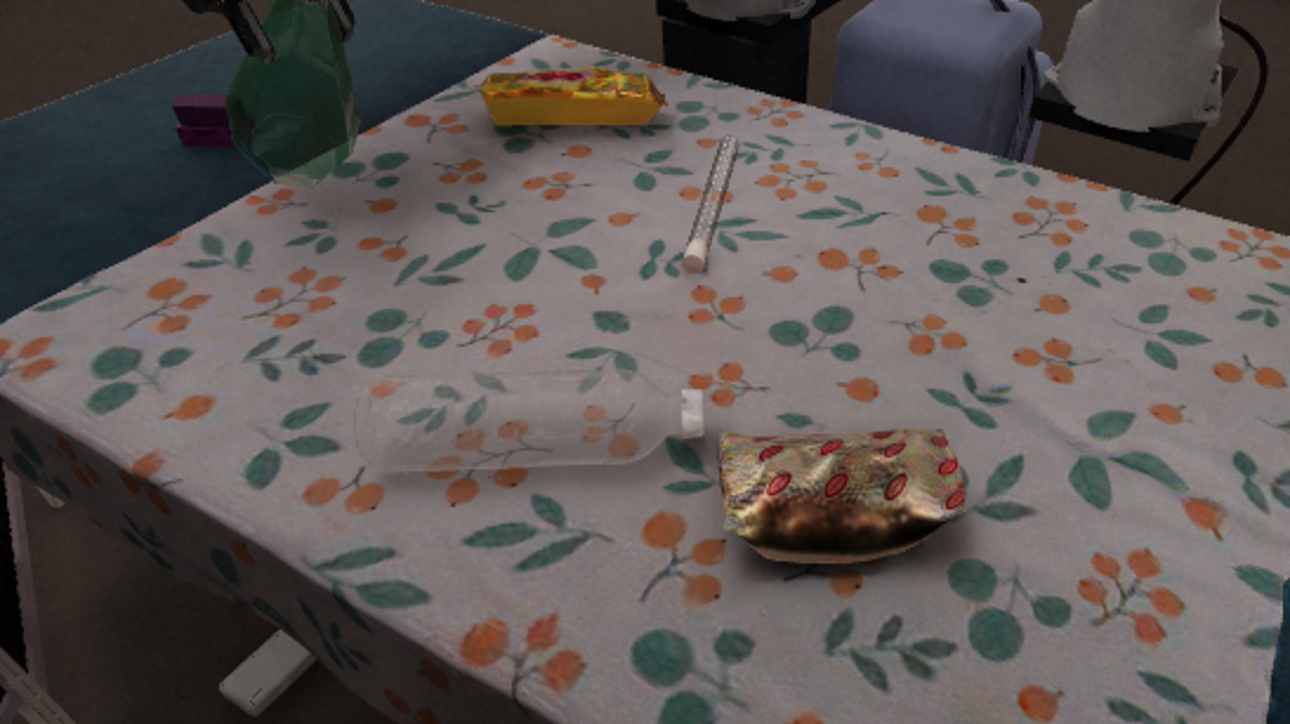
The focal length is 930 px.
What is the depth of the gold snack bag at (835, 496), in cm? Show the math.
Physical size ≈ 14.3 cm
Endpoints: (724, 496), (963, 496)
Size in pixels = 963 − 724 = 239 px
Depth = focal length × physical size / size in pixels = 930 × 14.3 / 239 = 55.6 cm
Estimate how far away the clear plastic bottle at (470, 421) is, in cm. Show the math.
Physical size ≈ 20.0 cm
Endpoints: (354, 425), (681, 414)
Size in pixels = √((681 − 354)² + (425 − 414)²) = 327 px
Depth = focal length × physical size / size in pixels = 930 × 20.0 / 327 = 56.9 cm
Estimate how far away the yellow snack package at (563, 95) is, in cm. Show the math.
Physical size ≈ 18.2 cm
Endpoints: (481, 95), (665, 95)
Size in pixels = 665 − 481 = 184 px
Depth = focal length × physical size / size in pixels = 930 × 18.2 / 184 = 92.0 cm
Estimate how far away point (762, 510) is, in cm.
54.1
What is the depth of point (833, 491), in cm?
55.1
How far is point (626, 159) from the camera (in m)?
0.915
